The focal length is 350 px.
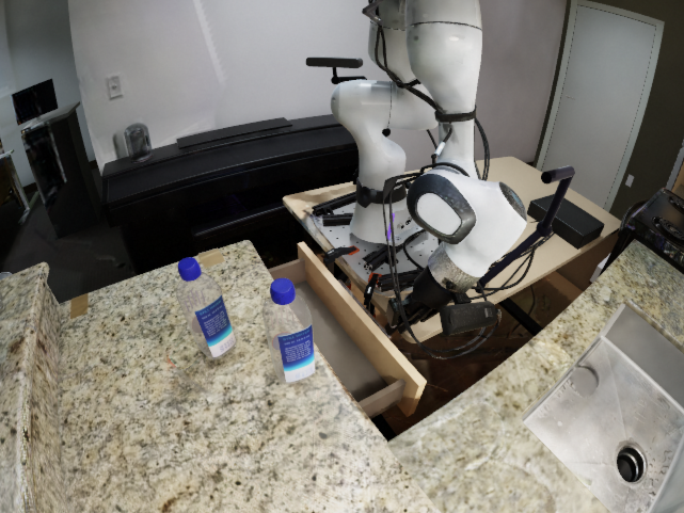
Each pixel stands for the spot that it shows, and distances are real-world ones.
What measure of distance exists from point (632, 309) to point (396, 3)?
874 mm

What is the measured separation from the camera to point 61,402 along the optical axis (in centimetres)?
41.8

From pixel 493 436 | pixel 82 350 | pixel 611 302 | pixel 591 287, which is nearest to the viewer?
pixel 493 436

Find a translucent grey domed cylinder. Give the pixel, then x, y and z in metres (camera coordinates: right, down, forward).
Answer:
(137,137), at (-0.930, -0.542, 1.315)

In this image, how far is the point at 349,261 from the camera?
2.787ft

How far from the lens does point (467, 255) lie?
49.2 centimetres

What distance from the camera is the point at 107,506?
307mm

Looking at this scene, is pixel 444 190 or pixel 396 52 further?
pixel 396 52

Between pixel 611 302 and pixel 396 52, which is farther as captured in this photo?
pixel 611 302

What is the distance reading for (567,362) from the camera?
522 millimetres

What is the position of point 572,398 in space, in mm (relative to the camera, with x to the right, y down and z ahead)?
(516, 318, 610)

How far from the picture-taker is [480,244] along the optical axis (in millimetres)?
470

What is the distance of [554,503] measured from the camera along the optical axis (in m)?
0.326

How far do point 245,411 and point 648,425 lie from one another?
88.6 centimetres

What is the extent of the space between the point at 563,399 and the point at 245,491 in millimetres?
665

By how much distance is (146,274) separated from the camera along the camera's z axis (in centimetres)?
68.9

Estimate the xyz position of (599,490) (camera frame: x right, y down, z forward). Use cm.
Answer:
(50.2, 45.9, 43.2)

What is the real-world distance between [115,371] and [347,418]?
0.402 metres
